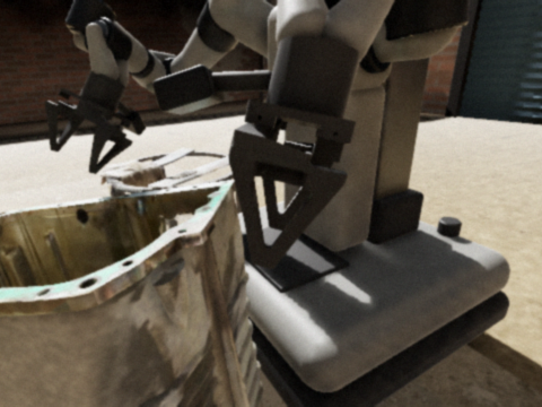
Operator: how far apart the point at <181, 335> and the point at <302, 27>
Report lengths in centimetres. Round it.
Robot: I'd say 25 centimeters.
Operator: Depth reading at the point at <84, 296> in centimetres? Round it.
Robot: Close to 20 centimeters.
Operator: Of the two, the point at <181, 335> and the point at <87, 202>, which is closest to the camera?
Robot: It's the point at <181, 335>.
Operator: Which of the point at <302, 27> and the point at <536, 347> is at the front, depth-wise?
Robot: The point at <302, 27> is closer.
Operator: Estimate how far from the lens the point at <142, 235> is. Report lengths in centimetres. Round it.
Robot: The camera is 42 centimeters from the point at <142, 235>.
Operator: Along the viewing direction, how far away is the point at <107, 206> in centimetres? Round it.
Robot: 41 centimeters from the camera.
